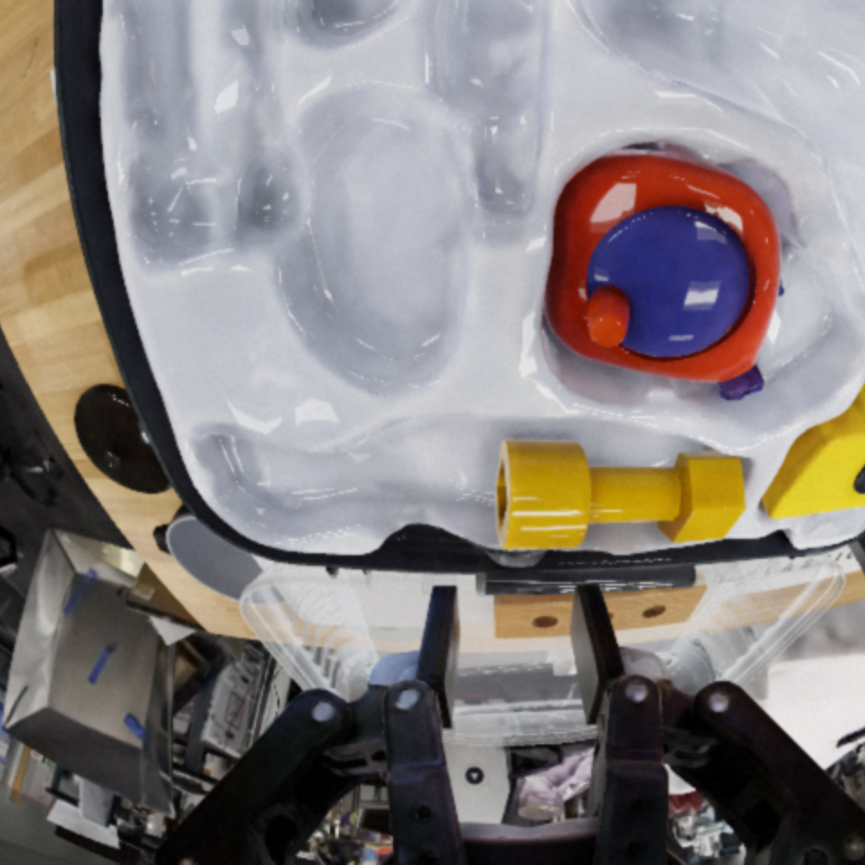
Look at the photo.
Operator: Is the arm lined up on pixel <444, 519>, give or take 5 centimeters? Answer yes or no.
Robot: Yes.
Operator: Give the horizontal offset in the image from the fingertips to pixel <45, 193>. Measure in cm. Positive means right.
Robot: -31.2
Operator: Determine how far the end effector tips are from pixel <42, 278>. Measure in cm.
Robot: 39.5
